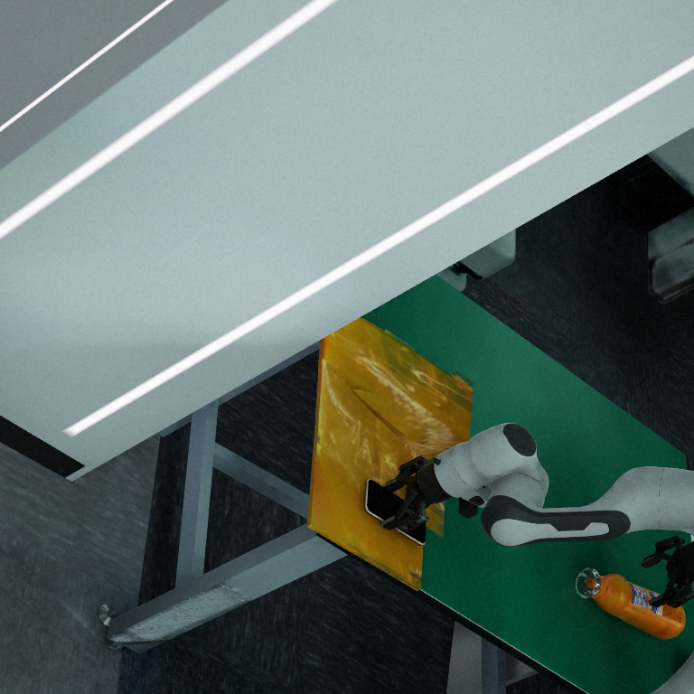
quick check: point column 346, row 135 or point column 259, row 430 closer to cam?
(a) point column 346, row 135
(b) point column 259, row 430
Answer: (a) point column 346, row 135
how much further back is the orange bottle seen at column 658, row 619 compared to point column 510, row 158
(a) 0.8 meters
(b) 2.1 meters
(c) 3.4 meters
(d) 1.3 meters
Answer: (a) 0.8 meters
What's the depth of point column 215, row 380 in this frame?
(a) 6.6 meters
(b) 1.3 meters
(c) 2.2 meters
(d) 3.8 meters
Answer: (d) 3.8 meters
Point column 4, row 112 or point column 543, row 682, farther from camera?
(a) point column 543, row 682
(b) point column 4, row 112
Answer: (a) point column 543, row 682
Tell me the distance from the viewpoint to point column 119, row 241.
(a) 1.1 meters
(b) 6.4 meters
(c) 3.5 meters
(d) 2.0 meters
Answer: (c) 3.5 meters
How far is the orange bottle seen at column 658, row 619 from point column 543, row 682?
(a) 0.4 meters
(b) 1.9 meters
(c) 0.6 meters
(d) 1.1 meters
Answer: (d) 1.1 meters
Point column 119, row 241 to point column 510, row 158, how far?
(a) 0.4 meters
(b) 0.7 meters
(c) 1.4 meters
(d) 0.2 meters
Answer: (b) 0.7 meters
